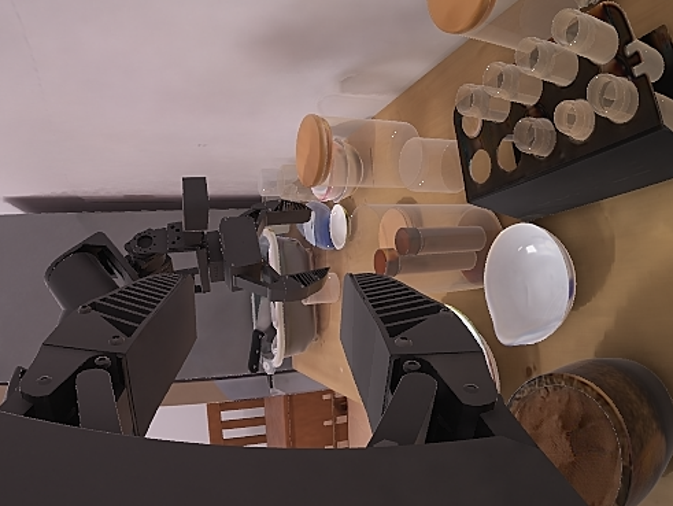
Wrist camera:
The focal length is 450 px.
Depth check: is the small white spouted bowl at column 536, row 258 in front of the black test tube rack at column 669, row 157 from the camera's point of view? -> no
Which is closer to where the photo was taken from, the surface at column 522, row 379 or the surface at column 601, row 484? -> surface at column 601, row 484
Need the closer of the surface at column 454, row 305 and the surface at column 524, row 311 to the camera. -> surface at column 524, row 311
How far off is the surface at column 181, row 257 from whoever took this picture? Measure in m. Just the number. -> 1.204
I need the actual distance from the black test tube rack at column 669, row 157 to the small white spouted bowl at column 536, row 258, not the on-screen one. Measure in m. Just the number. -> 0.191
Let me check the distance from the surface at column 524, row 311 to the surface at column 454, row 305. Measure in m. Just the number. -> 0.139
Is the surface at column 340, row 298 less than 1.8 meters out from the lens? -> yes
